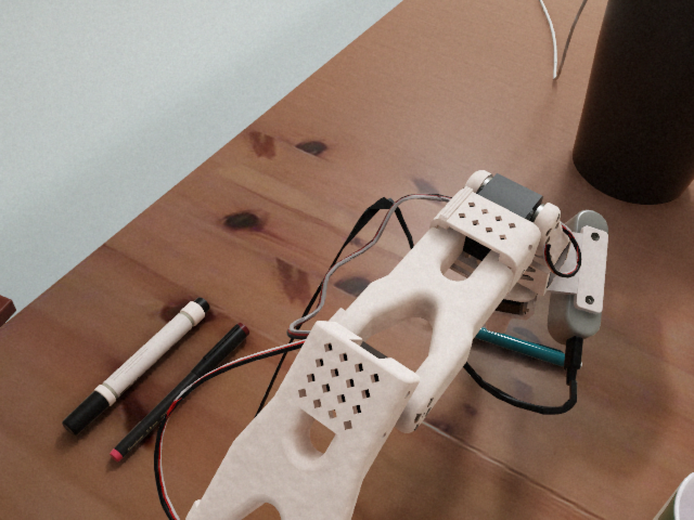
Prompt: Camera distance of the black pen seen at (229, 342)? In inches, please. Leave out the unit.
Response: 21.3

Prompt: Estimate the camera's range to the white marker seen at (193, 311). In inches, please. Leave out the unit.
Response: 21.9

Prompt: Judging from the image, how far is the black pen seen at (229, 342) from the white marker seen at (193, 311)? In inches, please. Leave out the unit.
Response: 1.6

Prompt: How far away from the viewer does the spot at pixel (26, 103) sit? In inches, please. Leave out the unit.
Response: 75.8

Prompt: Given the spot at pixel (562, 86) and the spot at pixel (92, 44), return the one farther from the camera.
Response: spot at pixel (92, 44)

